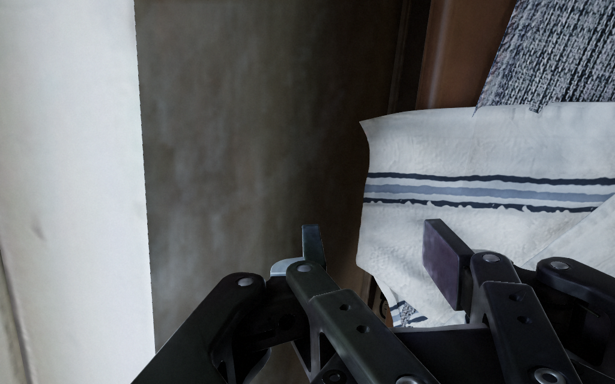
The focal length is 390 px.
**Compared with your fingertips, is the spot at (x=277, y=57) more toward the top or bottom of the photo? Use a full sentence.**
The spot at (x=277, y=57) is nearer the top of the photo than the fingertips.

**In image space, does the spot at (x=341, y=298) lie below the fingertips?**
Yes.

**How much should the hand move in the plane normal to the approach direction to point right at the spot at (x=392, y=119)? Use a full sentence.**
To center the spot at (x=392, y=119) on the tool axis, the gripper moves 0.7 inches to the right and 1.8 inches up.

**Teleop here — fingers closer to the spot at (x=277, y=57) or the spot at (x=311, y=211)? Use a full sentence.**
The fingertips lie closer to one of the spot at (x=277, y=57) and the spot at (x=311, y=211): the spot at (x=277, y=57).

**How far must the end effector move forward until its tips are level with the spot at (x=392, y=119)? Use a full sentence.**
Along the tool axis, the spot at (x=392, y=119) sits beyond the tool tip by 1.9 inches.

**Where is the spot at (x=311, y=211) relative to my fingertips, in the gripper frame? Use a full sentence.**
In the tool frame, the offset from the fingertips to the spot at (x=311, y=211) is 0.7 inches to the left, 1.7 inches down and 6.3 inches forward.

